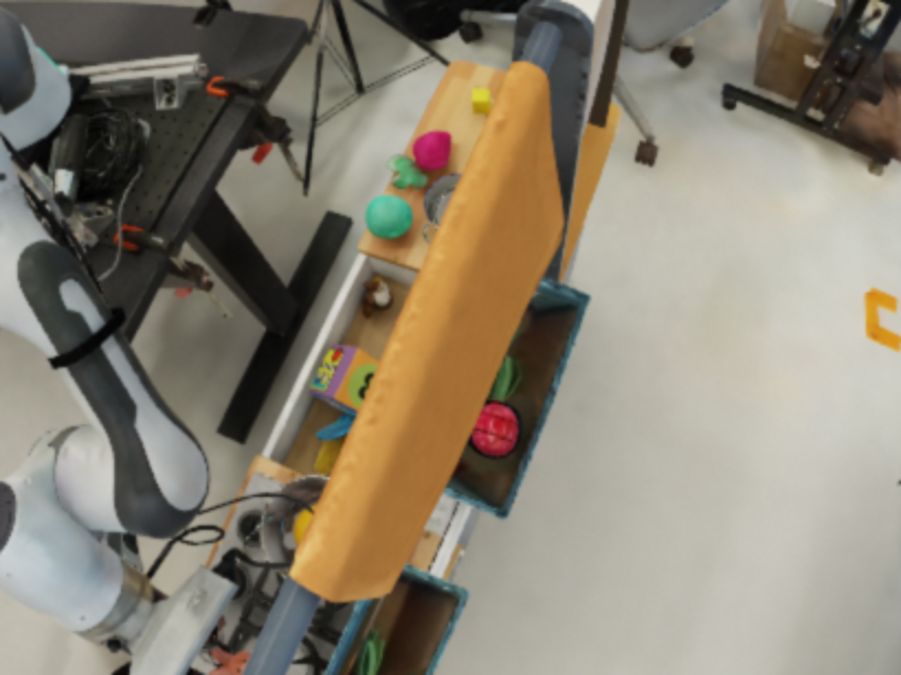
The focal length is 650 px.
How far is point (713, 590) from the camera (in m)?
1.22
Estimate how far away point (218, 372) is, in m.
1.55
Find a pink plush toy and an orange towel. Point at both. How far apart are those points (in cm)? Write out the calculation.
Pink plush toy: at (425, 148), depth: about 92.2 cm
Orange towel: at (354, 552), depth: about 31.7 cm
Offset across the image: about 43.4 cm
Depth offset = 92.2 - 31.7 = 60.5 cm
Total distance = sqrt(offset across the image^2 + depth offset^2) = sqrt(43.4^2 + 60.5^2) = 74.5 cm
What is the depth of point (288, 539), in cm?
79.3
